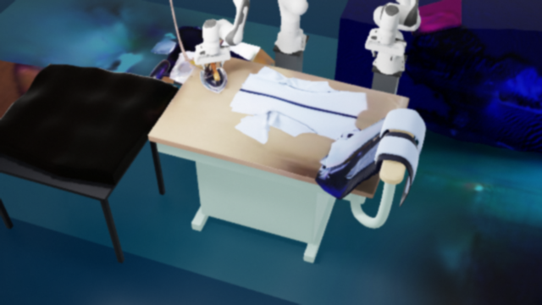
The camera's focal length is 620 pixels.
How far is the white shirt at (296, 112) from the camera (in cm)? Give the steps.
Physical size ≈ 70.0 cm
Opposite edges: (233, 97), (356, 127)
Size in pixels = √((356 - 233)² + (127 - 97)²) = 127 px
Distance from the camera = focal length · physical size / size in pixels = 620 · 70.0 / 127 = 341.7 cm
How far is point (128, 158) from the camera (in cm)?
327.7
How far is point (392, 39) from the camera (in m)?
3.097
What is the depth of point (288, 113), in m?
3.379
